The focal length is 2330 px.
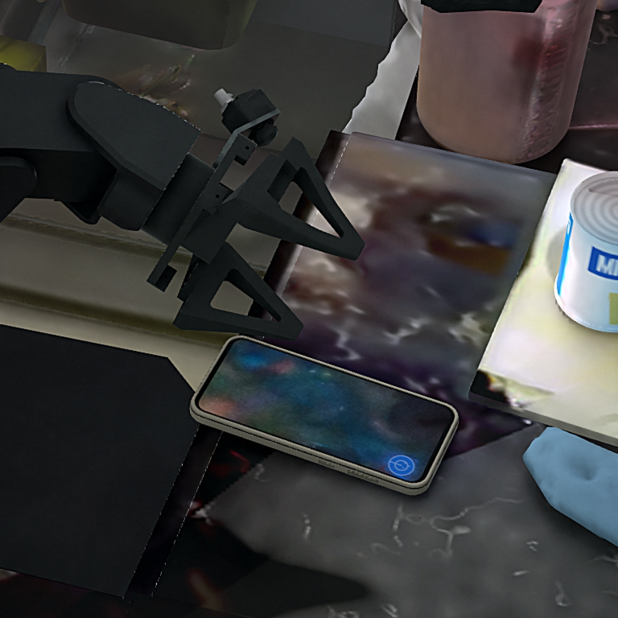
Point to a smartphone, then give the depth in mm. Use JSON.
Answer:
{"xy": [344, 438], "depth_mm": 1491}

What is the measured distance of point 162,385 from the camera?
2.355 meters

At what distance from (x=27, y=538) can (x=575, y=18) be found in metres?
0.721

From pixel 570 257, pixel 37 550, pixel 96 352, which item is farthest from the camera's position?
pixel 96 352

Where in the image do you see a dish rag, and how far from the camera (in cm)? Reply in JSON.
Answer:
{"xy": [591, 478], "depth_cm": 147.2}

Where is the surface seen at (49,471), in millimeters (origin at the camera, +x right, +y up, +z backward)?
(-253, -158, -2269)

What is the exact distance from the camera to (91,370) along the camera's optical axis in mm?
2364

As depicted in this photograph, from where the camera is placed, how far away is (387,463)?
4.851 feet

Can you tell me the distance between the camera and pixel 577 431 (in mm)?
1517

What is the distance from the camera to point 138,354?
2383mm

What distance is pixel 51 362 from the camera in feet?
7.770

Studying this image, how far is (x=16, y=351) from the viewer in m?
2.376

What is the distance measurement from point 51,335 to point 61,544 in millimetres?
272

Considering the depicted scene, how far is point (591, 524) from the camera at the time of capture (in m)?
1.447

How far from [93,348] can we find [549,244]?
853mm

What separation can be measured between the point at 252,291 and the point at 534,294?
20.9cm

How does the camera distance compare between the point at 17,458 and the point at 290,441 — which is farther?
the point at 17,458

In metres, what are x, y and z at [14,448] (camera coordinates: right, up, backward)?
(-0.289, -0.137, -2.287)

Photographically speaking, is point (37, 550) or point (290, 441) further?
point (37, 550)
